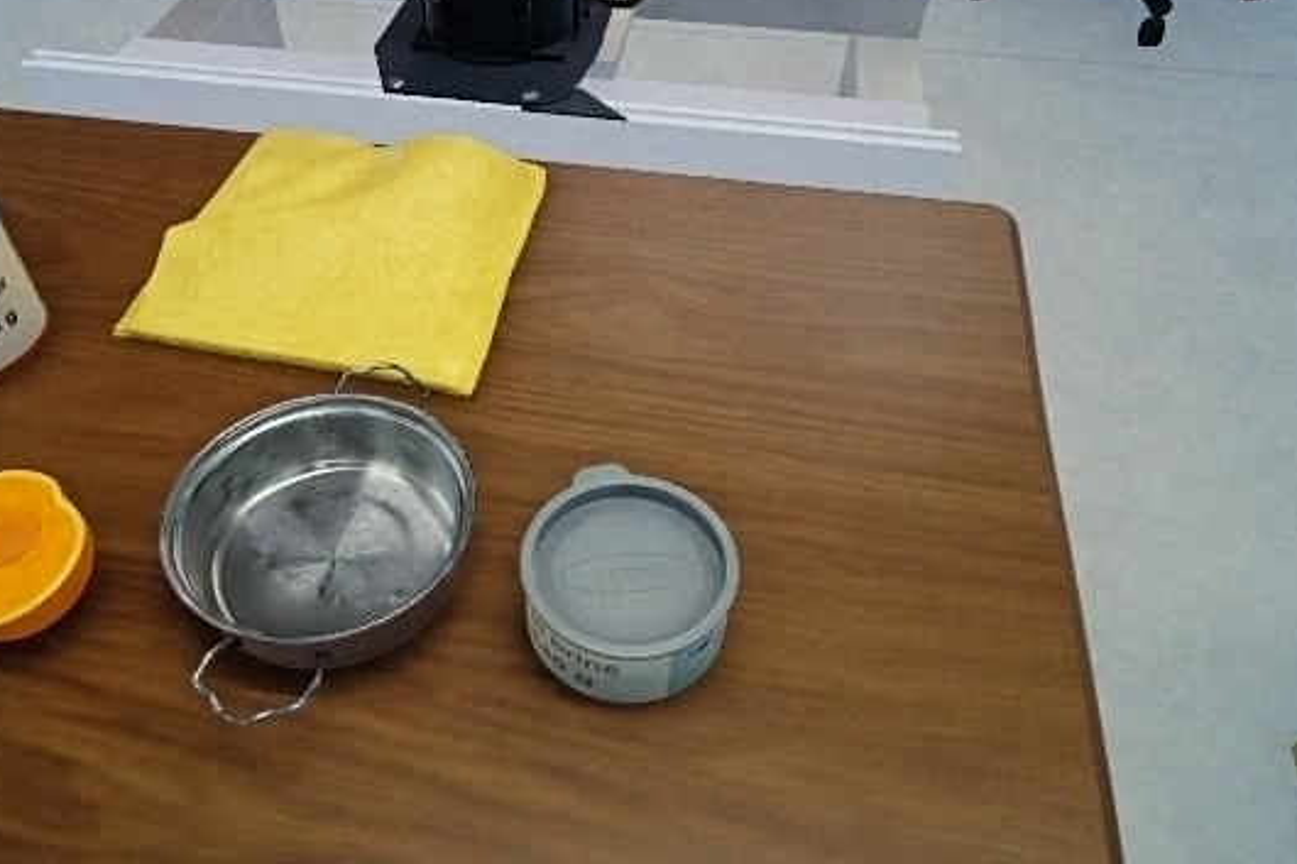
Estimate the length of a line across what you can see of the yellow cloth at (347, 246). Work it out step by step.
Real size ≈ 13.6 cm
Opposite edges: (196, 220), (510, 275)
Apparent size = sqrt((510 - 196)^2 + (275 - 220)^2) = 319 px
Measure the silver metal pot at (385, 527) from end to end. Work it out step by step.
Real size ≈ 9.6 cm
Opposite edges: (188, 607), (469, 461)
Apparent size = sqrt((469 - 188)^2 + (607 - 461)^2) = 317 px
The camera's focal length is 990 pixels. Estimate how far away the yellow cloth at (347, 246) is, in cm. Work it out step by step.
Distance from the camera = focal length * real size / apparent size = 990 * 13.6 / 319 = 42.2 cm
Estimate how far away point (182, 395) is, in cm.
38.7
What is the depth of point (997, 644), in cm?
30.8
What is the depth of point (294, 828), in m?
0.27
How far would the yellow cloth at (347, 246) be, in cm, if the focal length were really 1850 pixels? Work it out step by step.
Distance from the camera = focal length * real size / apparent size = 1850 * 13.6 / 319 = 78.9 cm
